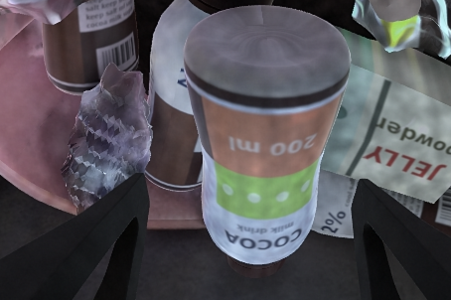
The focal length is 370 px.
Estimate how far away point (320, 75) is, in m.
0.096
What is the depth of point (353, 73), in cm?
14.1
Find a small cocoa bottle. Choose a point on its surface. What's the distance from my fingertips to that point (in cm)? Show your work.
Where the fingertips would meet: pixel (251, 190), depth ≈ 12.0 cm
Small cocoa bottle: pixel (249, 188), depth ≈ 12.9 cm
Forward = object depth − fingertip depth = 12.9 − 12.0 = 0.9 cm
Right of the fingertips ≈ 0.0 cm
Down from the fingertips ≈ 0.0 cm
Straight-line distance = √(forward² + right² + down²) = √(0.9² + 0.0² + 0.0²) = 0.9 cm
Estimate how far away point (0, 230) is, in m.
0.229
